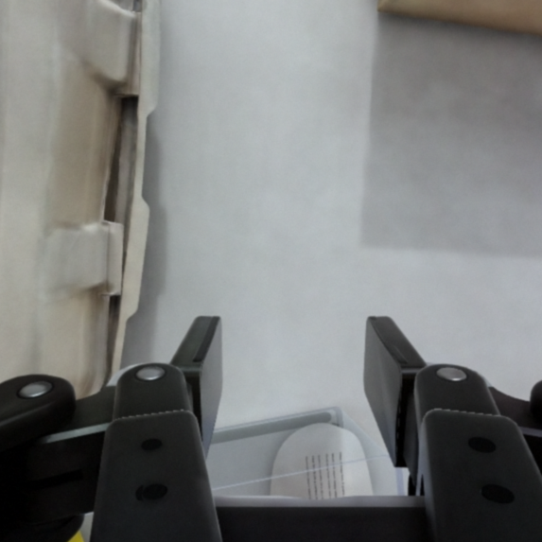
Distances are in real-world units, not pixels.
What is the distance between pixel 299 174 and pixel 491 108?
0.109m

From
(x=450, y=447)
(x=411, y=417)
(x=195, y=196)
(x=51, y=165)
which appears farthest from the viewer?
(x=195, y=196)

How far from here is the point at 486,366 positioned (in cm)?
28.7

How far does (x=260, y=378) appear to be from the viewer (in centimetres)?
27.0

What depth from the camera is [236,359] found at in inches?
10.46

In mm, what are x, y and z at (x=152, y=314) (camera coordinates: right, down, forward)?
(-62, 23, 255)

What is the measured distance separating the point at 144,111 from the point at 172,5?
0.234 ft

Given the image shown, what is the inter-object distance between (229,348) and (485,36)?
212 millimetres

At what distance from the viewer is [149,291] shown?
0.252 m

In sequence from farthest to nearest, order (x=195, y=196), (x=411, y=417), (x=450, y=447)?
(x=195, y=196)
(x=411, y=417)
(x=450, y=447)

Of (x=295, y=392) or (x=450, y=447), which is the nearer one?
(x=450, y=447)

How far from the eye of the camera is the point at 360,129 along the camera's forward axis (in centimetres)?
25.0

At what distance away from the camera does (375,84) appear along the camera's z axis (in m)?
0.247

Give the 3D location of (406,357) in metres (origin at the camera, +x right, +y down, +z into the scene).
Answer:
(0.028, 0.018, 0.101)

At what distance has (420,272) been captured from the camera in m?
0.270

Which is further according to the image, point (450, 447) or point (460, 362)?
point (460, 362)

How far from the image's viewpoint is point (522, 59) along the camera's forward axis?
10.01 inches

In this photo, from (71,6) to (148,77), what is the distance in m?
0.036

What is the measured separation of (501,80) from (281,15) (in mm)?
121

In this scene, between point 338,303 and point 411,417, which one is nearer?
point 411,417

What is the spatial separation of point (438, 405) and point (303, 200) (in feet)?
0.614

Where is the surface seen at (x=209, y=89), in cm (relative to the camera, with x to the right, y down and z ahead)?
(-3.0, -8.9, 23.7)

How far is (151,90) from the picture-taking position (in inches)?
7.55
